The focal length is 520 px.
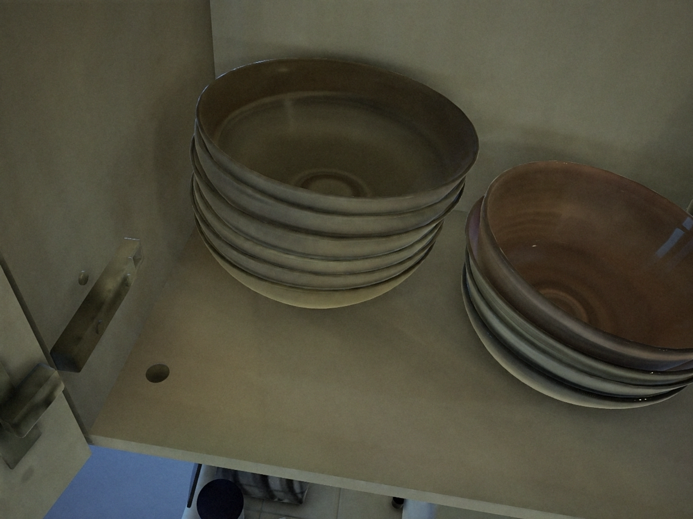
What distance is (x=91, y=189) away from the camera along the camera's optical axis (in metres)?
0.273

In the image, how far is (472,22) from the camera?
39.3 cm

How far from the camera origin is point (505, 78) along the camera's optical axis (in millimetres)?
418

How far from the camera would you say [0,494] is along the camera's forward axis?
252 millimetres

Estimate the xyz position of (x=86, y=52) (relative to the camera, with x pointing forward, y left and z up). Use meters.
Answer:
(0.249, 0.125, 0.099)

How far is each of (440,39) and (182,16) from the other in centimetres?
19.2

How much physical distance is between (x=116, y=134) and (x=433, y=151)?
0.698ft

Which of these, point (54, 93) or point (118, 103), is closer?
point (54, 93)

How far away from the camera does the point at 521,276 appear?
0.301 m

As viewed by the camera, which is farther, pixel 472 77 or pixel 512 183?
pixel 472 77

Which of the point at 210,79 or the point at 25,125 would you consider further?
the point at 210,79

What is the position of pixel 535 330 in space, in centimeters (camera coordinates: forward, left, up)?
(30.1, -10.9, -4.1)

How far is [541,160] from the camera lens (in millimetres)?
464

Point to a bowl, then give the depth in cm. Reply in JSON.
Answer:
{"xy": [372, 291], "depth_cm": 33.6}

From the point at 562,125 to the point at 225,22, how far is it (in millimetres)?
291

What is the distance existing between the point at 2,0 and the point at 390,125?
0.270 meters

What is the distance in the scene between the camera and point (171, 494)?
5.357 feet

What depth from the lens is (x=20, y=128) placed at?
21.0cm
